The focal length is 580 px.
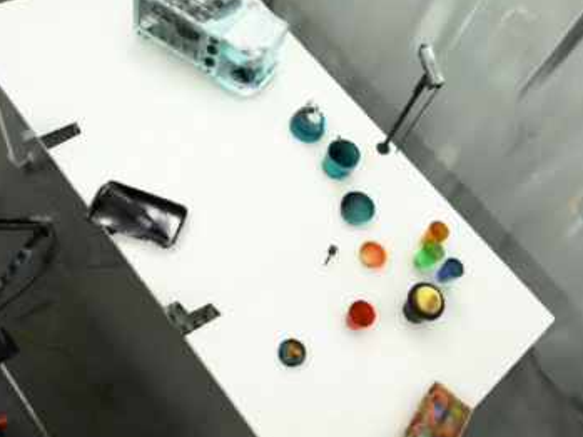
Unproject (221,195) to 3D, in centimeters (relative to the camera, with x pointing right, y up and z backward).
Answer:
(-20.4, 6.7, -171.7)

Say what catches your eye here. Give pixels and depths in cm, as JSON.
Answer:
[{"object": "black tray", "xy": [109, 217], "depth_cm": 160.7}, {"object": "teal pot", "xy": [338, 167], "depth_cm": 177.6}, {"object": "blue cup", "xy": [448, 271], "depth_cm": 173.3}, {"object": "teal pan", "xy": [356, 205], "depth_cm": 180.3}, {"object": "toaster oven", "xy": [202, 39], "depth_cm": 177.4}]

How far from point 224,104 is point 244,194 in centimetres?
33.6

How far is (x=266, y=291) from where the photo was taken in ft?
5.281

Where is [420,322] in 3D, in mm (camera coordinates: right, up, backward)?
(367, -297, -1652)

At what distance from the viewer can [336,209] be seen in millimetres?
1785

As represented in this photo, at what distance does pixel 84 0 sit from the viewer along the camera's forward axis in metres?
1.947

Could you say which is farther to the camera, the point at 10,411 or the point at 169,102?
the point at 169,102

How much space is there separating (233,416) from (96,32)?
4.683 feet

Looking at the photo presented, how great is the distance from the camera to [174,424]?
2.146m

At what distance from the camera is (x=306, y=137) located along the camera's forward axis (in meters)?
1.855

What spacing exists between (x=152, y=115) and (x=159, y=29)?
316 mm

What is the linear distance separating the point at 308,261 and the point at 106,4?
1108mm

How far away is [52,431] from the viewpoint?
205.4 cm

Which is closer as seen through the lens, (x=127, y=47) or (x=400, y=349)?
(x=400, y=349)

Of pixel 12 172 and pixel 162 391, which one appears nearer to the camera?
pixel 162 391

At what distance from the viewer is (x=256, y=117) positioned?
1.881 m

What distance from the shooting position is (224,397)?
7.305ft
